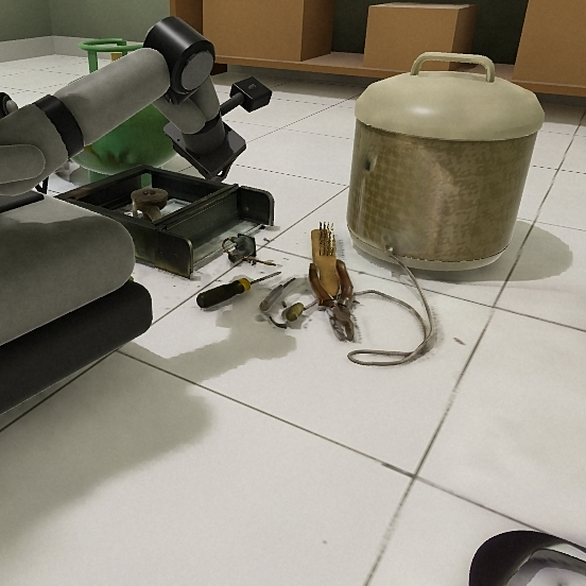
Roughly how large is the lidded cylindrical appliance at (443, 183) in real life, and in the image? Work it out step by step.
Real span: about 33.9 cm
Edge pixels: (437, 270), (454, 53)
Span in the image = sqrt((454 - 437)^2 + (270 - 53)^2) = 218 px
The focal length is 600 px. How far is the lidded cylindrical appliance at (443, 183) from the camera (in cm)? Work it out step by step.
Depth = focal length * real span / span in the image = 600 * 33.9 / 218 = 93.3 cm
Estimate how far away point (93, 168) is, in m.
1.33
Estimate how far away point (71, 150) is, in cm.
59.7
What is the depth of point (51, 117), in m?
0.58
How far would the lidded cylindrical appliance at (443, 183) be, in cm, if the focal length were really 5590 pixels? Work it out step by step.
Depth = focal length * real span / span in the image = 5590 * 33.9 / 218 = 869.3 cm
